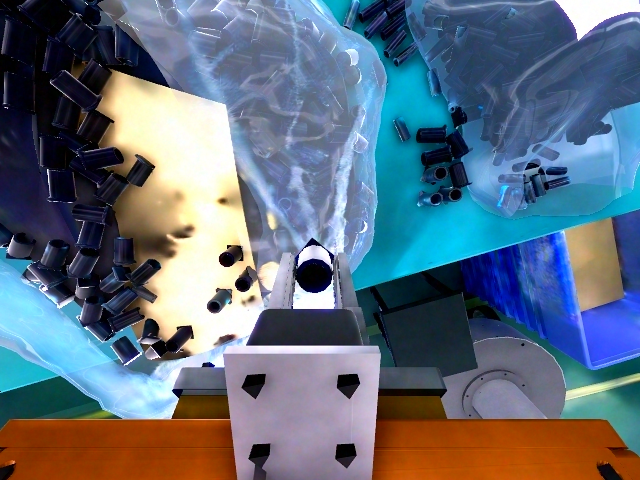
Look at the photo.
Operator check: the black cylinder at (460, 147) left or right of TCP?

right

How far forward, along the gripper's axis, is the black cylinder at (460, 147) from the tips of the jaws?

approx. 23.1 cm

